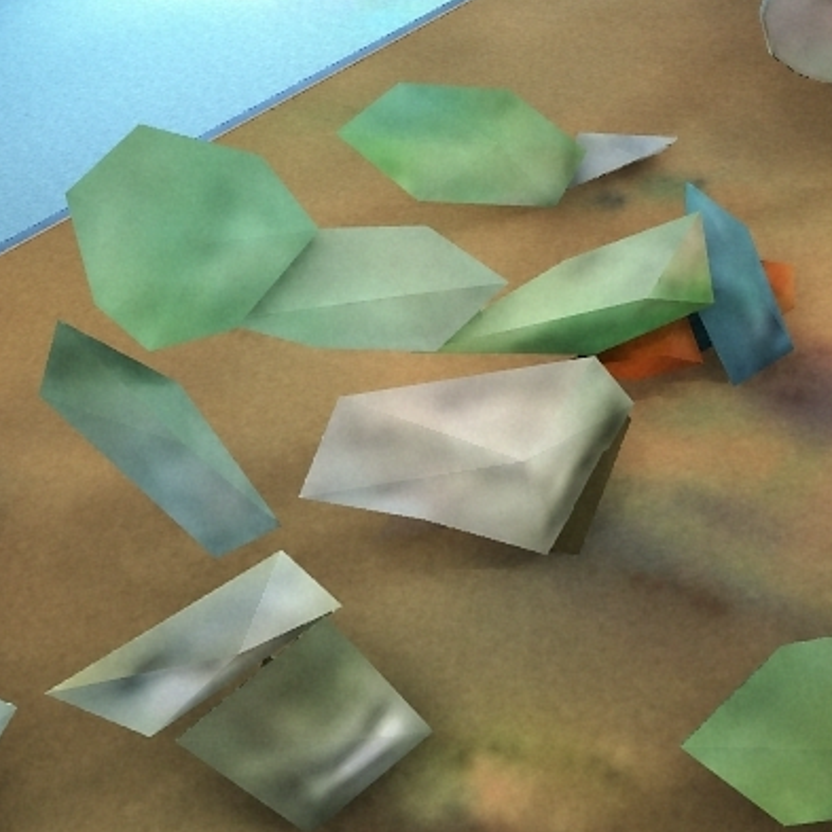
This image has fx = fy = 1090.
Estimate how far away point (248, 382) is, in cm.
35.5
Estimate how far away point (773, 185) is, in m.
0.38
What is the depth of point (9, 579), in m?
0.31
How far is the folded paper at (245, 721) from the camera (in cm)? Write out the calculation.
Real size ≈ 5.7 cm
Opposite edges: (169, 617), (321, 824)
Apparent size = √((321 − 169)² + (824 − 617)²) = 257 px
Depth = focal length × real size / apparent size = 1090 × 5.7 / 257 = 24.2 cm
